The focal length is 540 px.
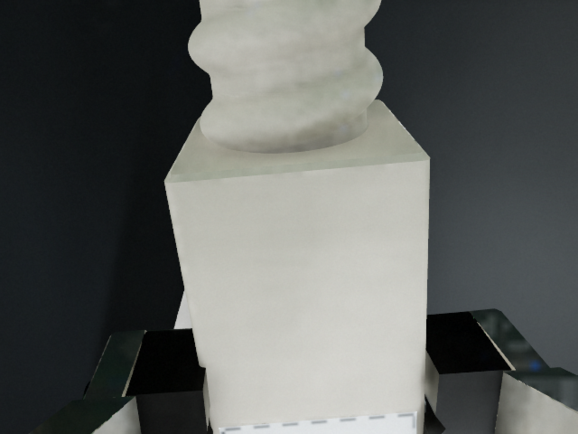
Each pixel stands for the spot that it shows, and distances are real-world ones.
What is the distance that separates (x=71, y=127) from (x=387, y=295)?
0.11 metres

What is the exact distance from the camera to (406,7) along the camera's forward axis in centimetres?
13.8

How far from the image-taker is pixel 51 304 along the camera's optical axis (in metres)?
0.17

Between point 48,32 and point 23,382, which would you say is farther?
point 23,382

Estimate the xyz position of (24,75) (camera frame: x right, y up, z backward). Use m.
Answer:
(-0.070, 0.037, -0.143)

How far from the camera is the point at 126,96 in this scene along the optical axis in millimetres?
145

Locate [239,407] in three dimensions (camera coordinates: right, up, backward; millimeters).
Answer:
(-7, -26, -73)

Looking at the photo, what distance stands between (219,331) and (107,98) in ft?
0.32

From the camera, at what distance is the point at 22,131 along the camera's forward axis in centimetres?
14.8

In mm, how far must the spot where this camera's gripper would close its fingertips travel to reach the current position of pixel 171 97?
91

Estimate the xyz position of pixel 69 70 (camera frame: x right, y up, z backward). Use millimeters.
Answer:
(-58, 39, -142)

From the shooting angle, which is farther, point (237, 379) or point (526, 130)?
point (526, 130)

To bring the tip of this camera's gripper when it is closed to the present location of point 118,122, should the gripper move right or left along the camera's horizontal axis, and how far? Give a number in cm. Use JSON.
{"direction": "left", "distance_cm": 5.0}

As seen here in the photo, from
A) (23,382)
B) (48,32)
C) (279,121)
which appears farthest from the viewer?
(23,382)

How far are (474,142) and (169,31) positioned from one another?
8.8cm

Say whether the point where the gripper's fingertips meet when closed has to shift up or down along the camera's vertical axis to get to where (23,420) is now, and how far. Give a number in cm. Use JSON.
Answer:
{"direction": "down", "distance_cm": 4.8}

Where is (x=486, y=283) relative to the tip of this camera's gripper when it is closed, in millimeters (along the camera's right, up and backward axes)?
(59, 2, -88)

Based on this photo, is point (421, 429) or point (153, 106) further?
point (153, 106)

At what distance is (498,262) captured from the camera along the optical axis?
168 mm

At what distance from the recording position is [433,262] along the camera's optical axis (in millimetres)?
168

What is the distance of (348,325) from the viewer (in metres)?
0.07

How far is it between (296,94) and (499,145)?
0.361ft

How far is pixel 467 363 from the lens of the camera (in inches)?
2.77

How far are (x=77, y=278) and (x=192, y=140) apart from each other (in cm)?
11.2

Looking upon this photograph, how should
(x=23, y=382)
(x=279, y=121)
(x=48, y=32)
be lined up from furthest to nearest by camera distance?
1. (x=23, y=382)
2. (x=48, y=32)
3. (x=279, y=121)

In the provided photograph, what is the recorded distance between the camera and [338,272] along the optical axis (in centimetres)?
6.5
